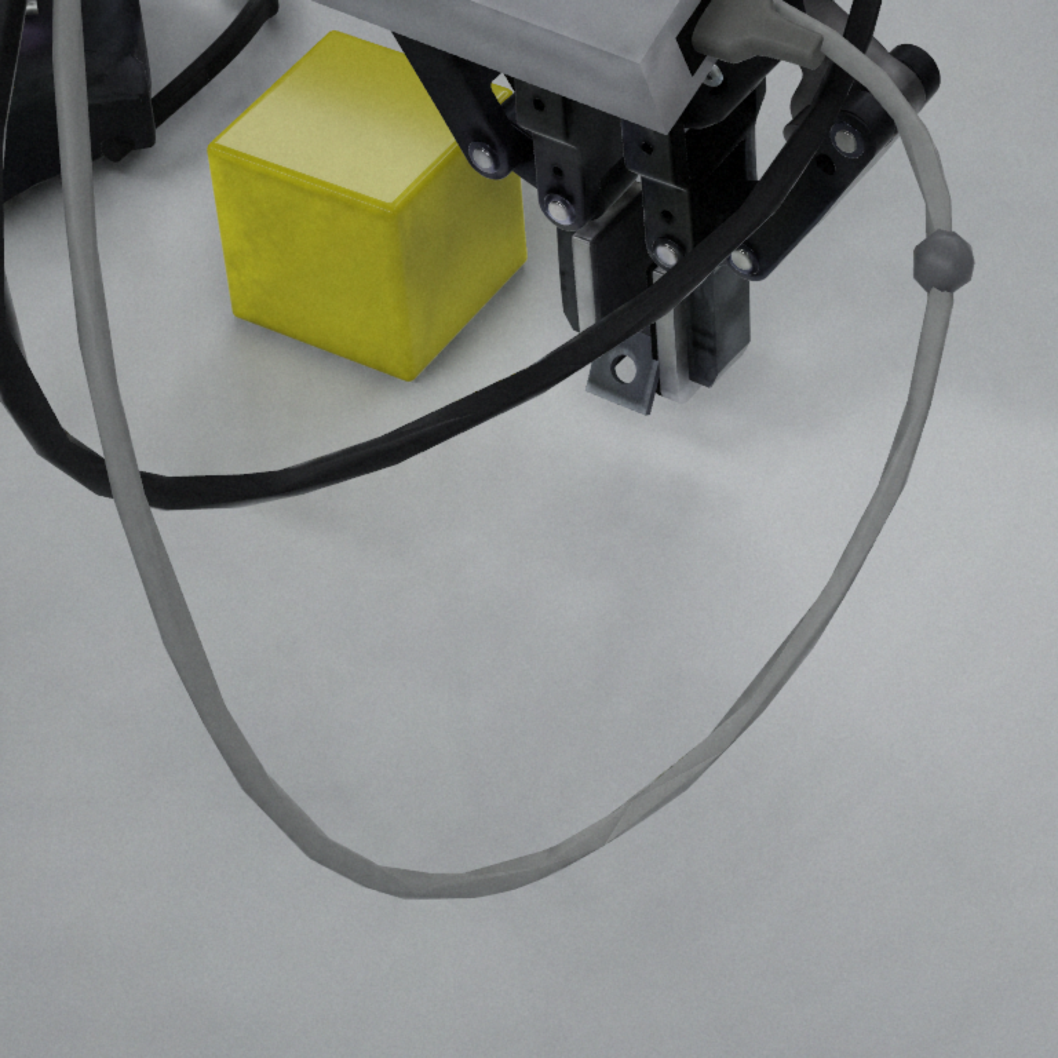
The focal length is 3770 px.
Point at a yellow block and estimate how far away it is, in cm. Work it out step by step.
Pixel: (376, 229)
Endpoints: (246, 108), (458, 332)
Apparent span = √((458 − 246)² + (332 − 108)²) = 308 px
Real span ≈ 6.8 cm
Depth = focal length × real span ÷ apparent span = 3770 × 6.8 ÷ 308 = 83.2 cm
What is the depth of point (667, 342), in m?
0.781
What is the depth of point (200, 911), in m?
0.726
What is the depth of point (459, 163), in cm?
81.8
